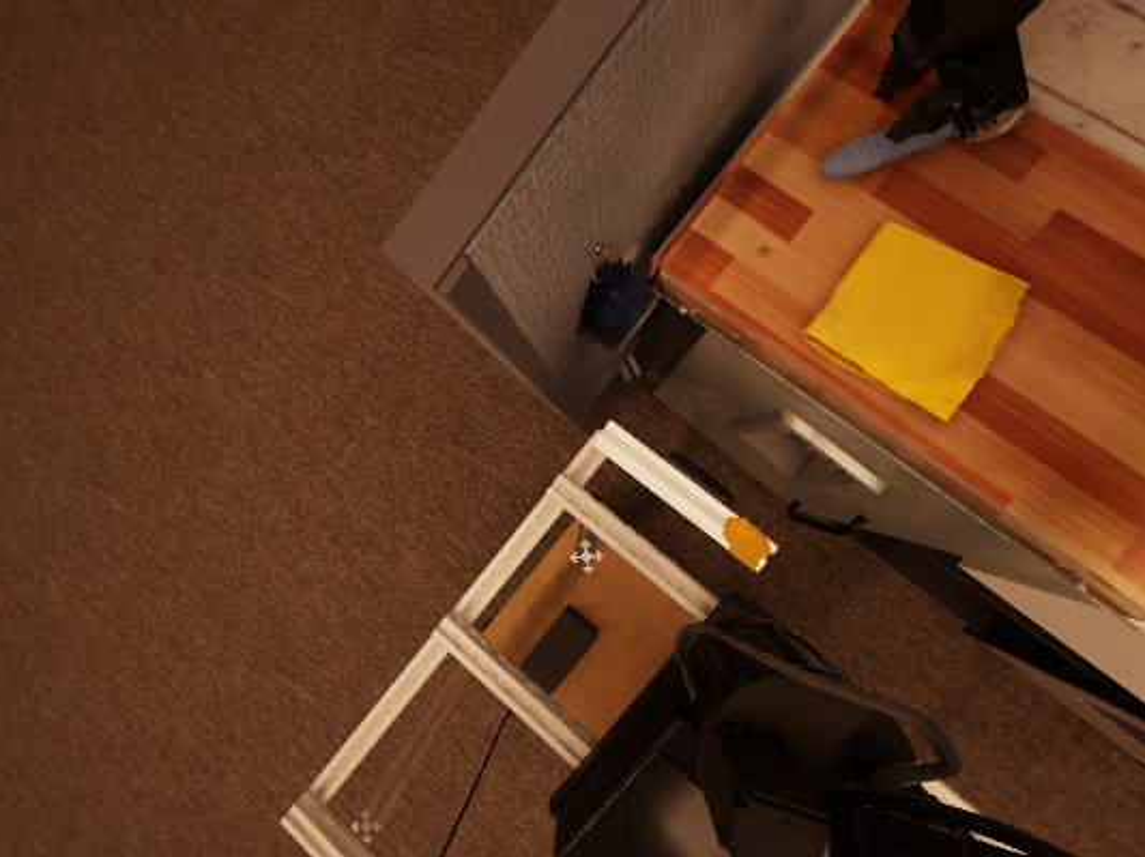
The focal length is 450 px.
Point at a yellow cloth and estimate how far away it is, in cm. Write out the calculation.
Location: (909, 291)
Opposite edges: (875, 384), (953, 251)
Apparent size = sqrt((953 - 875)**2 + (384 - 251)**2) = 154 px
True size ~ 10.5 cm
Distance from the camera = focal length * true size / apparent size = 450 * 10.5 / 154 = 30.7 cm
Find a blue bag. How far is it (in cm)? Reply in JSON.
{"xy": [613, 331], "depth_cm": 35.8}
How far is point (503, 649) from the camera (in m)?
0.703
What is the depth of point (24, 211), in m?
1.091
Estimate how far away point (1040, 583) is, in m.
0.364
